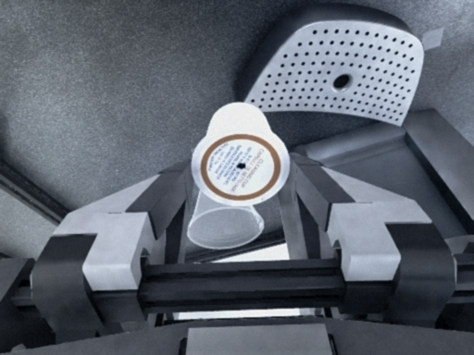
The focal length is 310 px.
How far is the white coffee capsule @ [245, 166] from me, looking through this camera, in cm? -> 16.6cm.
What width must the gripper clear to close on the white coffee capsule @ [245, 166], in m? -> 0.049m.
